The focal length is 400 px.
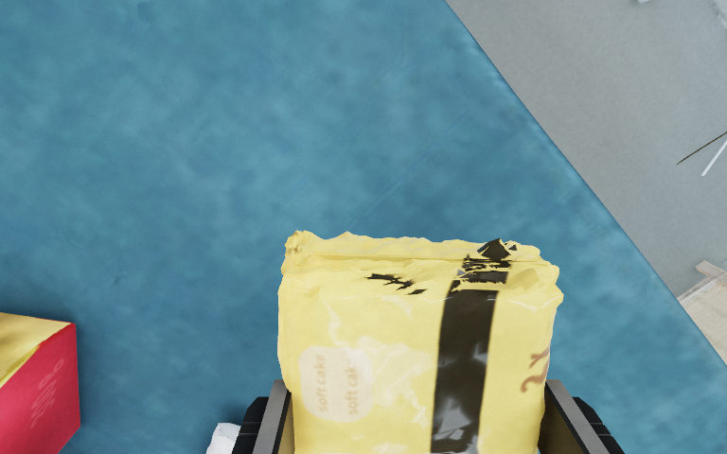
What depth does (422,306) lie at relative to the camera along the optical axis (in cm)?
10.7

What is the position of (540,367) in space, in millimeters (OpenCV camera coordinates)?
(53, 42, 118)

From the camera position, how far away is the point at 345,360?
4.46 inches

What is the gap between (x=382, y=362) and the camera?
112 millimetres

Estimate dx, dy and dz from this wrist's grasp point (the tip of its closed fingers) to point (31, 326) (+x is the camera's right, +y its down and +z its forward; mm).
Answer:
(-242, 10, 130)

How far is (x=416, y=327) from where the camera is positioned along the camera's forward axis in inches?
4.29

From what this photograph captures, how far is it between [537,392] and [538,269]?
0.123ft

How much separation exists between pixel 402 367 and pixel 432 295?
0.02 metres

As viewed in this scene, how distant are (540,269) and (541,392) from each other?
0.04m

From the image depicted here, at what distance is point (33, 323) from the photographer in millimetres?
272

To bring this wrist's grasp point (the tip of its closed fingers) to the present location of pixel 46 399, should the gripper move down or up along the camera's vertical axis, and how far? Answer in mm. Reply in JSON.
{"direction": "down", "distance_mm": 57}

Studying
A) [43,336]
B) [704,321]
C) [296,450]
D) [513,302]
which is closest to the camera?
[513,302]

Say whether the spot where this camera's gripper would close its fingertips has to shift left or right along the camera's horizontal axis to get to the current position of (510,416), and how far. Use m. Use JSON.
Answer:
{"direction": "right", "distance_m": 0.027}

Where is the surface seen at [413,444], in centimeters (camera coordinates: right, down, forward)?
(1.5, 6.7, 12.3)

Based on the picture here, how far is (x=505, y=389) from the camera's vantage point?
0.12 m

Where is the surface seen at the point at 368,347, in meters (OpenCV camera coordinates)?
(0.001, 0.034, 0.112)

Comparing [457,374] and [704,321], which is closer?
[457,374]

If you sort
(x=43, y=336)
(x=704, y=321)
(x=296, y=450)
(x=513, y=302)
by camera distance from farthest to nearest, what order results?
(x=704, y=321), (x=43, y=336), (x=296, y=450), (x=513, y=302)

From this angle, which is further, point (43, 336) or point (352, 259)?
point (43, 336)

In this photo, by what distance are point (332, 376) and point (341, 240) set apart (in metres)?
0.04

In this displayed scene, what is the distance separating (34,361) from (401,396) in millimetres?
256

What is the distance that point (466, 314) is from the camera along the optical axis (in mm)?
108

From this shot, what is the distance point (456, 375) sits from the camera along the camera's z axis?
11.4 cm

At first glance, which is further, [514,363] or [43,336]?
[43,336]

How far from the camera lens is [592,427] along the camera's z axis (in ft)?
0.38

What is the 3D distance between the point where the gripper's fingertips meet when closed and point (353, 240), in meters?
0.06
